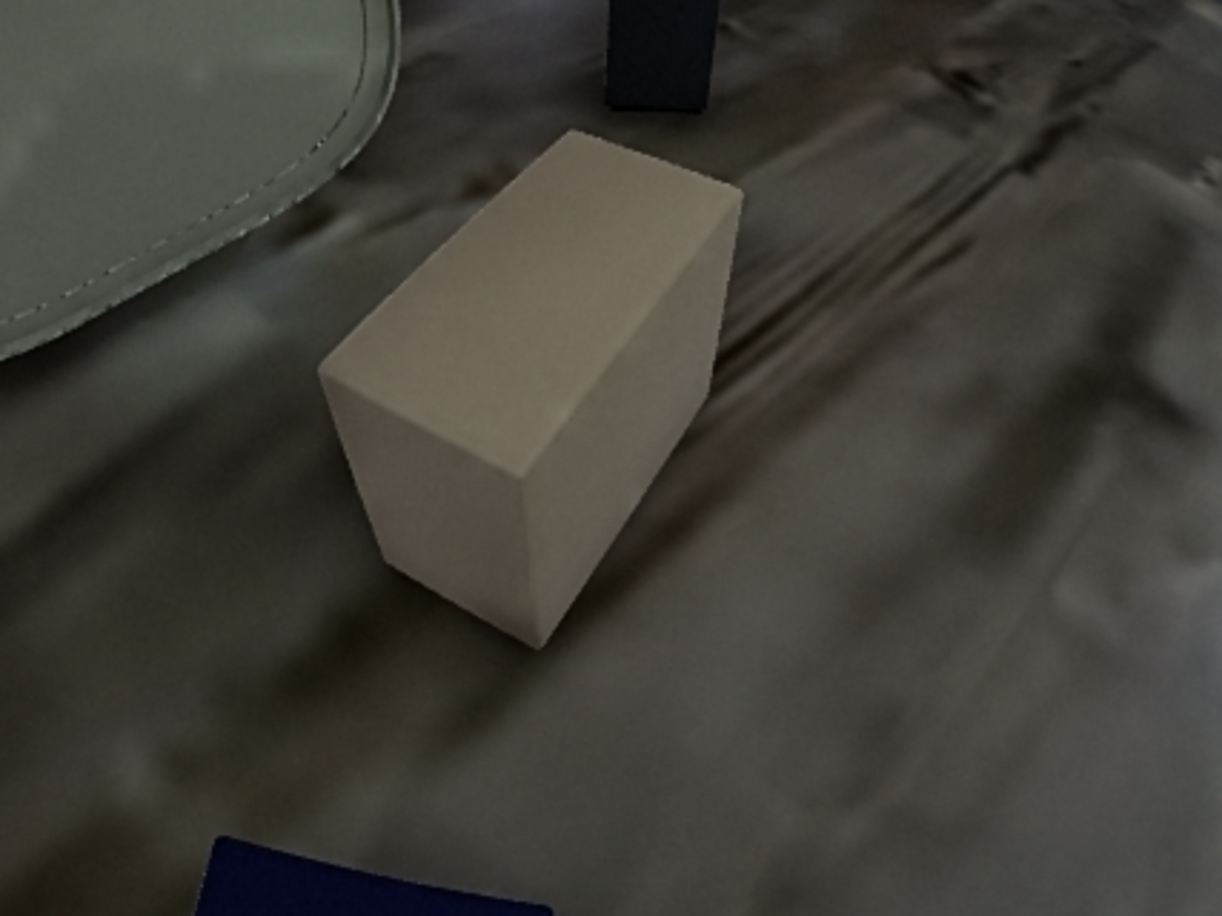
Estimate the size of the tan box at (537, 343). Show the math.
Actual span ≈ 13.8 cm
Opposite edges: (392, 566), (658, 160)
Span in pixels = √((658 - 392)² + (566 - 160)²) = 485 px
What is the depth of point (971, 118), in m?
0.454
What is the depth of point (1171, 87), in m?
0.521
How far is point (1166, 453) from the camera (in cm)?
30.5
